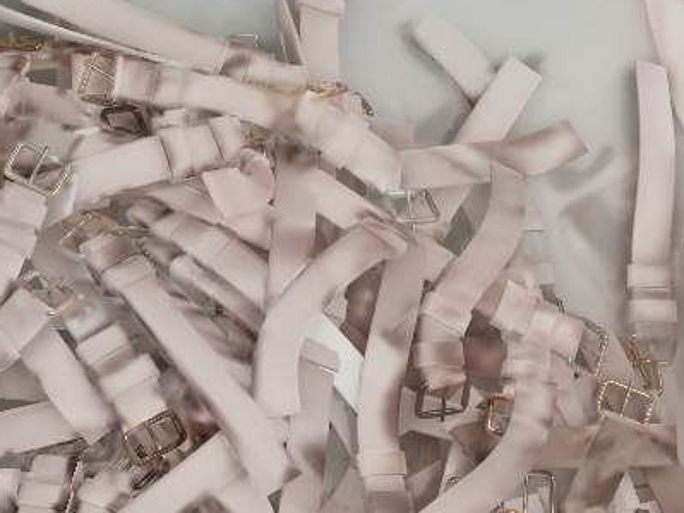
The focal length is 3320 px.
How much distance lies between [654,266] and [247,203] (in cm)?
26.4

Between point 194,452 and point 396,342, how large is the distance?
11.1cm

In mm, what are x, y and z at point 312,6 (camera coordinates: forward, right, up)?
(1577, -14, 119)

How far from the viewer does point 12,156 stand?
58.11 inches

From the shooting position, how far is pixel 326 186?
1516 mm

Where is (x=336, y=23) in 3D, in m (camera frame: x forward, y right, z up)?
(1.580, -0.002, 0.111)

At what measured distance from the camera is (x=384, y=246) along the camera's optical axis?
1.50 metres

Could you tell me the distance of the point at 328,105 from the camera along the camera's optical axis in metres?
1.52

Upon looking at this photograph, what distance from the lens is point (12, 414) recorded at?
1.47 meters

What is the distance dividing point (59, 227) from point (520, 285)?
221mm

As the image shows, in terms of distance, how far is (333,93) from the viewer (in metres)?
1.53

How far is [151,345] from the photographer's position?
1482 mm

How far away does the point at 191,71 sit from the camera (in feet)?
4.98

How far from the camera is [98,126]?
1.53m

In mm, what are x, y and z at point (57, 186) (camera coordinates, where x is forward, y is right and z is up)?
(1477, -127, 31)

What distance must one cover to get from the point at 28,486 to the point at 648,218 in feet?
1.12

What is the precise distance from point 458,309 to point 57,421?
0.624ft

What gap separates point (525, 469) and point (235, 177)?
198mm
